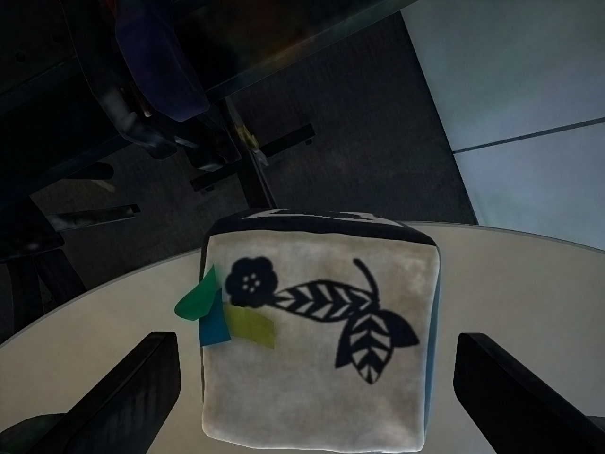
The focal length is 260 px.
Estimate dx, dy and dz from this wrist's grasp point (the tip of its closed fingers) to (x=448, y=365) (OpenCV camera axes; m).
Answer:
(0.094, 0.055, 0.082)

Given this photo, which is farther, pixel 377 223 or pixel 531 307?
pixel 531 307

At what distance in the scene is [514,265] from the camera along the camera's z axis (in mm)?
163

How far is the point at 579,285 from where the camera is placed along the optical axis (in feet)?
0.540

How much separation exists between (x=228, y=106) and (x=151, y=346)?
7.71 inches

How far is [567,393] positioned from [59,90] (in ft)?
1.289

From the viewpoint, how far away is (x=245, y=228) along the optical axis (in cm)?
8.3

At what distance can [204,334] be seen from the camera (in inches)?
2.81

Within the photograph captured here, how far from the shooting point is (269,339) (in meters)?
0.077

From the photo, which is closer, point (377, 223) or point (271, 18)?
point (377, 223)

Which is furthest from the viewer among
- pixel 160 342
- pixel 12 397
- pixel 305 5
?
pixel 12 397

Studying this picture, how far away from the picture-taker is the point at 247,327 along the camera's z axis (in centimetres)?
8.0

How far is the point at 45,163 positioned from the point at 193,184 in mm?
953

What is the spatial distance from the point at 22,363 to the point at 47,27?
0.709ft

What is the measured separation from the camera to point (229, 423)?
0.087 metres

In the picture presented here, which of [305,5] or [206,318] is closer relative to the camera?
[206,318]

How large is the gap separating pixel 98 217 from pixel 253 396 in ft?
1.112

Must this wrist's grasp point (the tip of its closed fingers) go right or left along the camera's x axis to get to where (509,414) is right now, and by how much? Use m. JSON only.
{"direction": "right", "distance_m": 0.043}

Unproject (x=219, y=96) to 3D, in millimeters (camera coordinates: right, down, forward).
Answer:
(-58, -90, 180)

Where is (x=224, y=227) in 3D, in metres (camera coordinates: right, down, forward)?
(-0.025, 0.000, 0.083)

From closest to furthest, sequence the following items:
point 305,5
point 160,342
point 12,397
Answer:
point 160,342
point 305,5
point 12,397

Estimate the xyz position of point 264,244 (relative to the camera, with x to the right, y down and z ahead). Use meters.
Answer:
(-0.012, 0.005, 0.081)

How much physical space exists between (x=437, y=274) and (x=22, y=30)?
25.0 centimetres

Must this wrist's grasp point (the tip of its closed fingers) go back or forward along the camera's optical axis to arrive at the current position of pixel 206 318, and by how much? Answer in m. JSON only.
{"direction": "back", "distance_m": 0.019}

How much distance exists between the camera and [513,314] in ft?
0.552

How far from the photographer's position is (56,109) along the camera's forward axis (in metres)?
0.168

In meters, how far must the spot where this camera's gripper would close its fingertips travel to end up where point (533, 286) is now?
0.160
